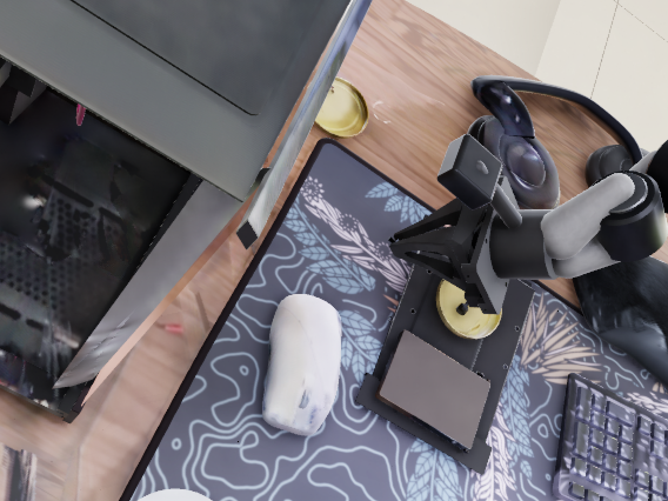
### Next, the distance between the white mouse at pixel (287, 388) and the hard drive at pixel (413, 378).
128 mm

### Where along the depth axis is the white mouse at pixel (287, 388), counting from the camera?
702 mm

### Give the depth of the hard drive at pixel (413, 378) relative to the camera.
770 mm

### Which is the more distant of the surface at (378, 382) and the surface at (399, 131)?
the surface at (399, 131)

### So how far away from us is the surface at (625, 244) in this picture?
668 mm

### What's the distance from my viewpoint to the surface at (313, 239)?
802 mm

